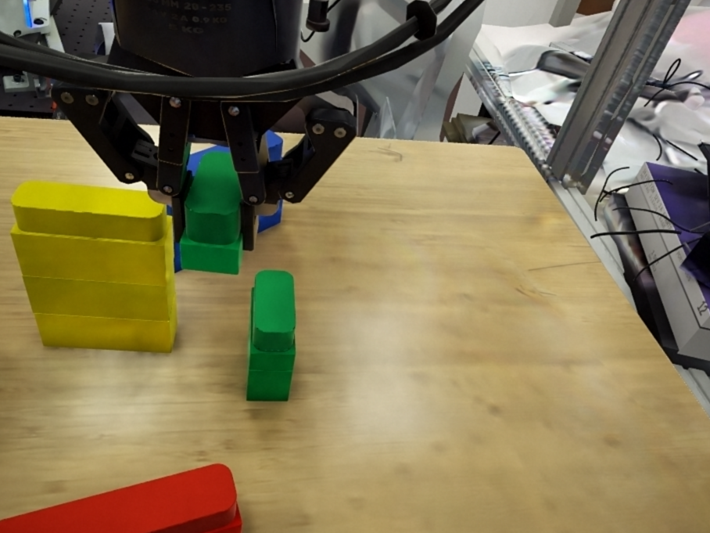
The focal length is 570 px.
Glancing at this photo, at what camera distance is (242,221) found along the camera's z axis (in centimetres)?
30.6

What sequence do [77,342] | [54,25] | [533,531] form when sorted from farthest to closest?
[54,25] > [77,342] > [533,531]

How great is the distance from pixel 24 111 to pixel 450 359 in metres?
0.626

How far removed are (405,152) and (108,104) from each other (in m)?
0.503

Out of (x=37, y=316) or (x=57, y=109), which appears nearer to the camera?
(x=37, y=316)

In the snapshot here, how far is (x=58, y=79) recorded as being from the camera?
0.137 m

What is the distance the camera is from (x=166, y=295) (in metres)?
0.403

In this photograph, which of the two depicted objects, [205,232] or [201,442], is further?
[201,442]

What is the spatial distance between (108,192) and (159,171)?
11.4 cm

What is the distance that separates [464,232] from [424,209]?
52 mm

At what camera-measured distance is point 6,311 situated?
1.472 ft

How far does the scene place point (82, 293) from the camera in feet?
1.300

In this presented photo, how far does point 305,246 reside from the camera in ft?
1.861

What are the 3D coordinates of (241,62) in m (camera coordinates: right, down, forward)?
(-0.042, -0.075, 0.208)

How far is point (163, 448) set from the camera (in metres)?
0.390

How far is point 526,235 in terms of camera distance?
2.112 ft

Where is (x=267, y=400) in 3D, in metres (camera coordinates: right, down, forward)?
(-0.066, 0.100, 0.430)
